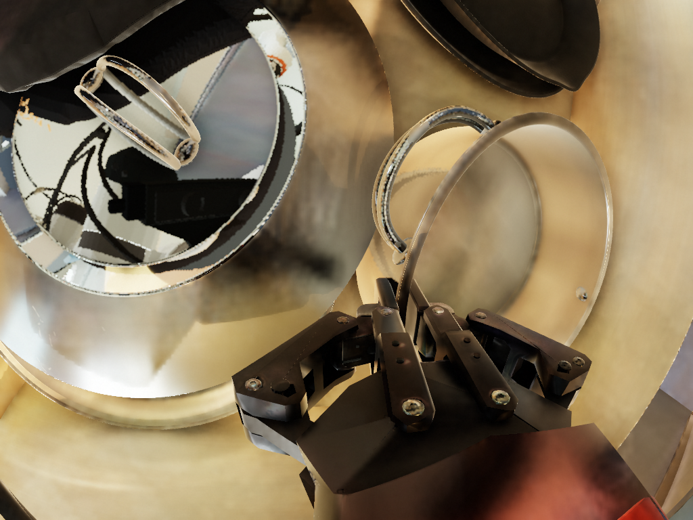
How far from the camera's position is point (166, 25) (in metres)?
0.089

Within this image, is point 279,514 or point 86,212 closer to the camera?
point 86,212

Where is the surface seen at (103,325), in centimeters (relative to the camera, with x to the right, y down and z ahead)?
(-10.6, 2.8, 10.0)

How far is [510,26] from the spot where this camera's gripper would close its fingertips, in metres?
0.260

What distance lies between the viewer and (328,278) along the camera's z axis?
163mm

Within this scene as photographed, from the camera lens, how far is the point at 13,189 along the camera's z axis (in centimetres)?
6.9

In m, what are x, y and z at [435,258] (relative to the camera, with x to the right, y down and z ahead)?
(0.073, -0.001, 0.241)

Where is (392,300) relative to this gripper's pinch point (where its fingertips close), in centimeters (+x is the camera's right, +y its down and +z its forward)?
(-0.5, -0.1, -3.1)

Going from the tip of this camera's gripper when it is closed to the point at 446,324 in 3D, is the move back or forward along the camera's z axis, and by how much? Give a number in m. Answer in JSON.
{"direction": "back", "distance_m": 0.057}

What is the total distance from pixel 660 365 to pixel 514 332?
0.205 m

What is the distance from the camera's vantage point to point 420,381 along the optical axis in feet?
0.259

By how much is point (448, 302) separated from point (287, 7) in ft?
0.824

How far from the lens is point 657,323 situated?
0.154 m

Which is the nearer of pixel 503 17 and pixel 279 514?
pixel 279 514

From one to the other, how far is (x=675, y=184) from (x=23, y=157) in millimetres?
425

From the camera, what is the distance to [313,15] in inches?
4.73

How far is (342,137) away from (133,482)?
0.827ft

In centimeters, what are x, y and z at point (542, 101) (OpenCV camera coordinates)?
(19.7, -15.9, 23.2)

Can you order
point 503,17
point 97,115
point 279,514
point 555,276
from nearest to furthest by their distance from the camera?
1. point 97,115
2. point 279,514
3. point 503,17
4. point 555,276

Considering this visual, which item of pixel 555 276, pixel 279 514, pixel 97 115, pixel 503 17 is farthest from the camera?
pixel 555 276

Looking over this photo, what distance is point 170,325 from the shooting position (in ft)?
0.382

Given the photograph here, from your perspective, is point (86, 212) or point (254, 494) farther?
point (254, 494)

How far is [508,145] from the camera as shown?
22.5 cm

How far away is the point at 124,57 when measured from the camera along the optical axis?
0.084 m

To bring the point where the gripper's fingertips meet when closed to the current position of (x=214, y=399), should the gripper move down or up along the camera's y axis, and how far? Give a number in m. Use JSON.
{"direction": "down", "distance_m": 0.090}

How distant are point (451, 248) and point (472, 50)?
0.170m

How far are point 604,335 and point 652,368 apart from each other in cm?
6.1
